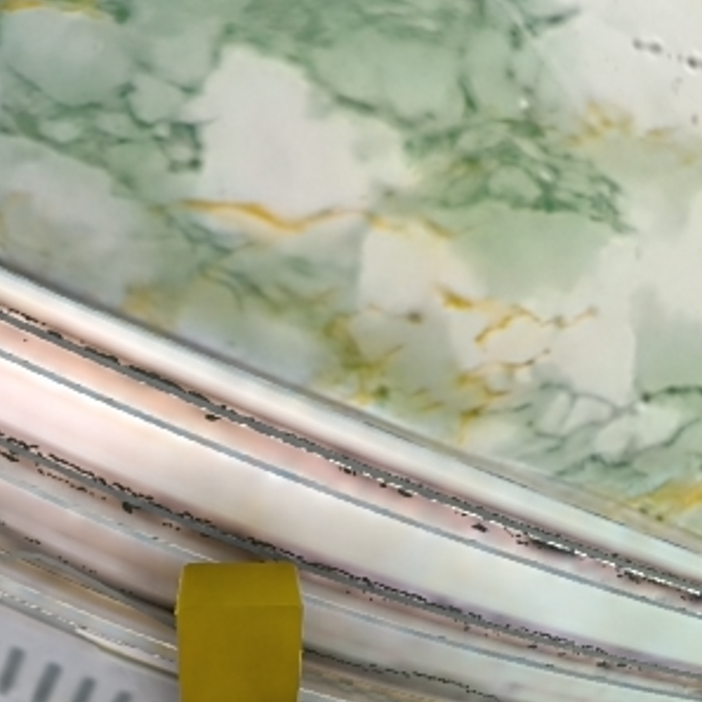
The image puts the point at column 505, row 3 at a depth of 15.4 cm.
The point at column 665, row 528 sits 19.1 cm from the camera.
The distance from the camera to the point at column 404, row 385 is 16.7 cm.
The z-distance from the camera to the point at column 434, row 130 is 15.7 cm.
